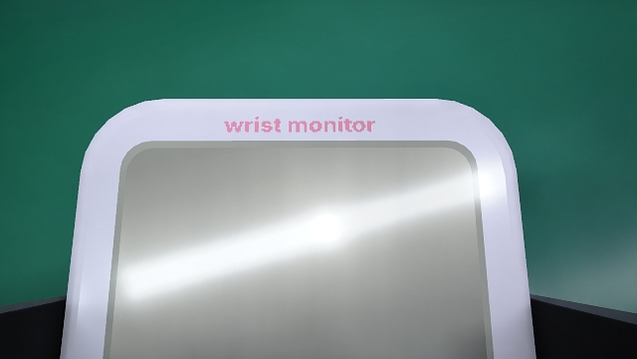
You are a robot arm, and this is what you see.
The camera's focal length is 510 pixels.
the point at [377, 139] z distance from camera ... 81 millimetres
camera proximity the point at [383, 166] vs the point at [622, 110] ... the point at [383, 166]
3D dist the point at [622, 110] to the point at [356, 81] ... 86 millimetres
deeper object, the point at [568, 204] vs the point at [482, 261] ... the point at [568, 204]
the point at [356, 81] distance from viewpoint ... 169 millimetres
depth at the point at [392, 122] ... 82 millimetres
